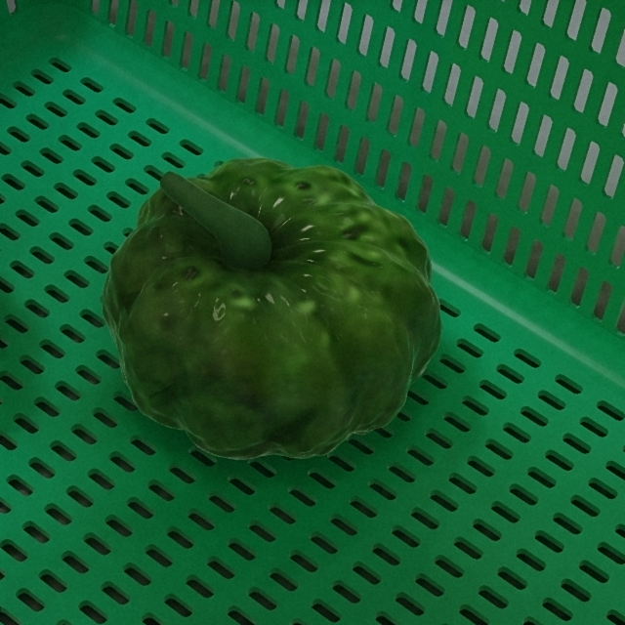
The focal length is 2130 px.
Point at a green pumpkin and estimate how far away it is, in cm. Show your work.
Location: (310, 294)
Edges: (135, 228), (407, 391)
Apparent span = sqrt((407 - 135)**2 + (391 - 228)**2) = 317 px
Physical span ~ 7.7 cm
Distance from the camera = focal length * physical span / apparent span = 2130 * 7.7 / 317 = 51.7 cm
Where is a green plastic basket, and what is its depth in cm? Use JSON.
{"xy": [98, 43], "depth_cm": 63.8}
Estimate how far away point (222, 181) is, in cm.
52.9
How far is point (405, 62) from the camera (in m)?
0.648
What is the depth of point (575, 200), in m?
0.608
